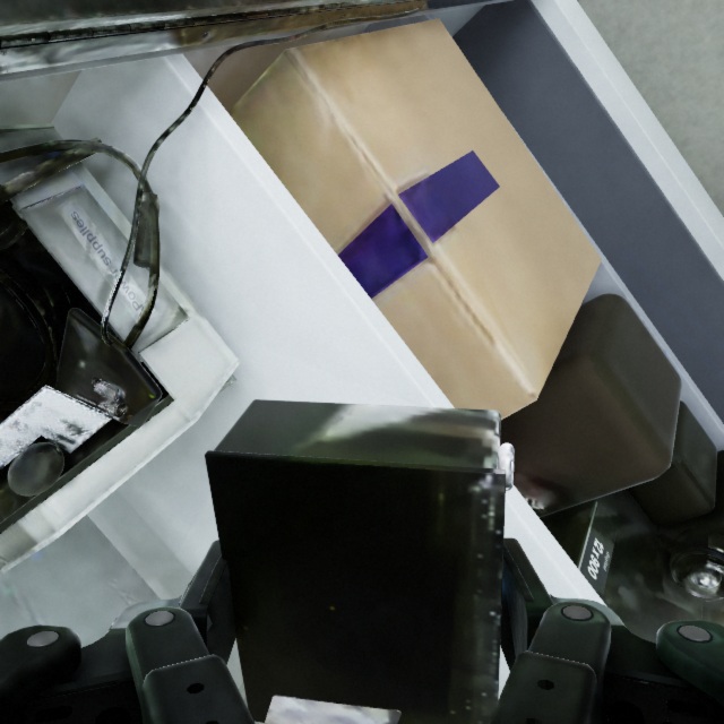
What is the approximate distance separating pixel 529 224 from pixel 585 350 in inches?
5.23

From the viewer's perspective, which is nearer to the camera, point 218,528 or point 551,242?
point 218,528

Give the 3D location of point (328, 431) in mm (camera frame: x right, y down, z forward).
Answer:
(-7, 15, 148)

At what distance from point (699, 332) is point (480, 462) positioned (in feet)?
3.933

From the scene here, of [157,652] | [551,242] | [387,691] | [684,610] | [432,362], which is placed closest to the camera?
[157,652]

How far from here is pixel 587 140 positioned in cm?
112.1

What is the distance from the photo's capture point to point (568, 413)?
2.132ft

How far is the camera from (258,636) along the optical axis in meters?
0.158

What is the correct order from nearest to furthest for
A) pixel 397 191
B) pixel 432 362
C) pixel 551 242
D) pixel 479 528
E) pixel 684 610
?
pixel 479 528, pixel 397 191, pixel 432 362, pixel 551 242, pixel 684 610

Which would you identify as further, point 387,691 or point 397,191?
point 397,191

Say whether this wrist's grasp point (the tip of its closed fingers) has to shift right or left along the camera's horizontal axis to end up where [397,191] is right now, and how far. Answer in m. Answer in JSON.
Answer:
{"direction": "right", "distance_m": 0.025}

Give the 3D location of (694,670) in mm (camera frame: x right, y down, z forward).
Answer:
(53, 49, 108)

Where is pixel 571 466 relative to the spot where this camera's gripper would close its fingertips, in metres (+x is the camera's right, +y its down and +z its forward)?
(0.210, 0.053, 0.504)

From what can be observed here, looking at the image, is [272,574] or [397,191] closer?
[272,574]

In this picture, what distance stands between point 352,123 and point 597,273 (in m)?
0.397

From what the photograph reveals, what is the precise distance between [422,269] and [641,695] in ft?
1.368

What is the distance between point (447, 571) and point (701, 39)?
129.1cm

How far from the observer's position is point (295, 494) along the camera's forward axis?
0.139m

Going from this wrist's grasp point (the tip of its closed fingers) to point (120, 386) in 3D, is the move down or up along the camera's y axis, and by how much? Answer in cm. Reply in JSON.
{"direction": "up", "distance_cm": 3.9}

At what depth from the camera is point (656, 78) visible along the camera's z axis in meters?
1.197

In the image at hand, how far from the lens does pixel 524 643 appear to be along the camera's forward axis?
0.132m

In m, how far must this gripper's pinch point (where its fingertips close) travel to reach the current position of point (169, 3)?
0.307

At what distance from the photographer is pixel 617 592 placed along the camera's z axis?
644 mm

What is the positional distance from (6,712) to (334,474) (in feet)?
0.216

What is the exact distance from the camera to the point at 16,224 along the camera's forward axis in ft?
1.167

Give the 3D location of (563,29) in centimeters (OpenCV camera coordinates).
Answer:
(32.3, -53.1, 107.5)

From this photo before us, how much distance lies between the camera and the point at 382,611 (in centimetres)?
14.7
